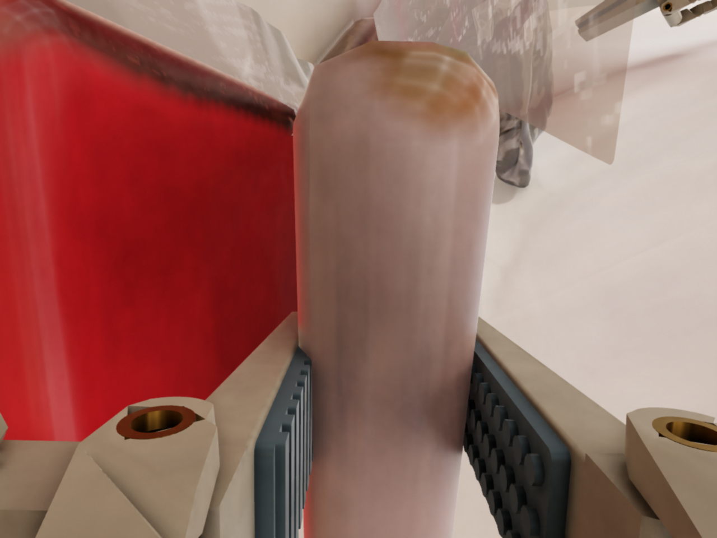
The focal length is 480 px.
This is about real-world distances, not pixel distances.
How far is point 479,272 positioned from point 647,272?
41.6cm

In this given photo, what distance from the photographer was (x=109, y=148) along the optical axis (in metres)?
0.100

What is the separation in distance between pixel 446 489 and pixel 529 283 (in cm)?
44.5

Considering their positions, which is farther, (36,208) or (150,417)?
(36,208)

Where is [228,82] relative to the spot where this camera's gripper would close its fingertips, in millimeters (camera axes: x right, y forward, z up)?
(-49, 59, 83)

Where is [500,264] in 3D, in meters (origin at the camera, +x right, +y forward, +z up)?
(0.164, 0.548, 0.005)

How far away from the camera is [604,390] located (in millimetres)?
316

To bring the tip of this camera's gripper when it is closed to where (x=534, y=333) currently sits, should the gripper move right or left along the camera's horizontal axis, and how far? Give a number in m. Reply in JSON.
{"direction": "right", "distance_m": 0.152}

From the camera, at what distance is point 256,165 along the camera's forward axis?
18.0cm

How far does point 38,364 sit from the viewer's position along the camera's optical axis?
9.2 centimetres

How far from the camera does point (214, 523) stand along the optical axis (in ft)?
0.116

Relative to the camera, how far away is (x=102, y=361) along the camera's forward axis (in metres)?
0.102

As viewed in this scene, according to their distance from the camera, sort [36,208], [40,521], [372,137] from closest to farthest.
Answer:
1. [40,521]
2. [372,137]
3. [36,208]

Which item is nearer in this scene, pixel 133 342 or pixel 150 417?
pixel 150 417

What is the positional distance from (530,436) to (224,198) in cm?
12.7

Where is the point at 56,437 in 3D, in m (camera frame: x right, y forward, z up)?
(-0.061, 0.096, -0.034)

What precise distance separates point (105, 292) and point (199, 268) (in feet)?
0.133

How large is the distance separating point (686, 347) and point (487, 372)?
320 millimetres

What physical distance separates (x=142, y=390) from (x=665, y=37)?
1.205 metres

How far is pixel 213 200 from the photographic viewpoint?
0.148 metres

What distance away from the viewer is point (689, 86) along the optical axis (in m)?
0.687

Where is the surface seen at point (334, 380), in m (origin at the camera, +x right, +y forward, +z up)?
(-0.004, 0.072, -0.017)

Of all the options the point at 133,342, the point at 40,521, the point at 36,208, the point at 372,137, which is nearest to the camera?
the point at 40,521

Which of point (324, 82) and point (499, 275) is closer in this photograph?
point (324, 82)

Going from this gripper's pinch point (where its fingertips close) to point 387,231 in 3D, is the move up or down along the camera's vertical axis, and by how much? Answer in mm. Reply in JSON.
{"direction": "up", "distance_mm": 25}

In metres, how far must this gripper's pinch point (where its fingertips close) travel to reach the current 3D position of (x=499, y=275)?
0.452

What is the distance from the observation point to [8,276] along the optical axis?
0.288 feet
